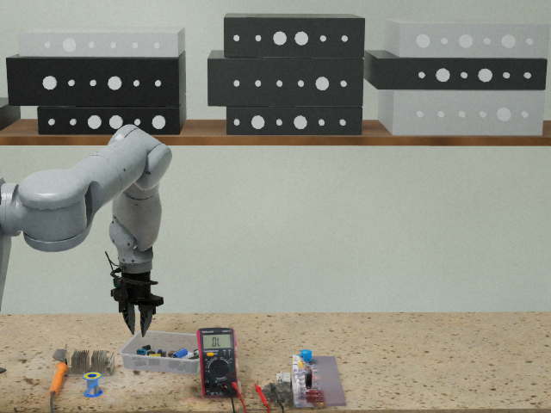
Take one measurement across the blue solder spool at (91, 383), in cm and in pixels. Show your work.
Real size ≈ 5.6 cm
Edges: (91, 371), (93, 397)
Apparent size = √((93 - 91)² + (397 - 371)²) = 26 px
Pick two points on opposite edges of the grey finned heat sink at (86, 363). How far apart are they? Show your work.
Real size ≈ 9.7 cm
Edges: (71, 363), (114, 363)
Apparent size = 114 - 71 = 43 px
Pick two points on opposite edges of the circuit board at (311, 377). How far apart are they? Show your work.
Real size ≈ 11.6 cm
Edges: (292, 378), (340, 377)
Apparent size = √((340 - 292)² + (378 - 377)²) = 48 px
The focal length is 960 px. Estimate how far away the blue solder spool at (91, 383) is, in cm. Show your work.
Distance = focal length · real size / apparent size = 960 · 5.6 / 26 = 206.8 cm
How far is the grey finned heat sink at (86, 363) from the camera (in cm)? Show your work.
Distance = focal length · real size / apparent size = 960 · 9.7 / 43 = 216.6 cm
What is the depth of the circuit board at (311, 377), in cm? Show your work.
Distance = focal length · real size / apparent size = 960 · 11.6 / 48 = 232.0 cm
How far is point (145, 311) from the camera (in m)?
2.223
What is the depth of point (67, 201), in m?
1.657
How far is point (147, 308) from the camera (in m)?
2.226
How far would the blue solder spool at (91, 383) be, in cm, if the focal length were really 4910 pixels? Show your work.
Distance = focal length · real size / apparent size = 4910 · 5.6 / 26 = 1057.5 cm
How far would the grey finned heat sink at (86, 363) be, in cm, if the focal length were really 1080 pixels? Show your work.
Distance = focal length · real size / apparent size = 1080 · 9.7 / 43 = 243.6 cm
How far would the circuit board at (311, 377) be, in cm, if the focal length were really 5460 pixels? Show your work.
Distance = focal length · real size / apparent size = 5460 · 11.6 / 48 = 1319.5 cm
